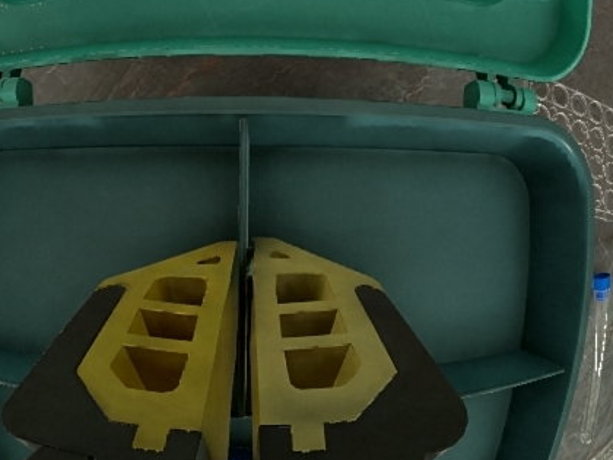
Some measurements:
### Say whether pixel (104, 456) is located less than 6 centimeters from the camera that shot this. Write 1 for yes and 0 for no.
1

### How far from the camera would you say pixel (578, 31) is? Tell me briefly.
It's roughly 9.0 centimeters from the lens.

### Now determine: pixel (314, 21) or pixel (502, 174), which is farther from the camera? Tell me briefly.
I think pixel (502, 174).

### In this picture, how far from the camera is pixel (273, 247)? Tell me briefly.
Looks like 9.3 centimeters.

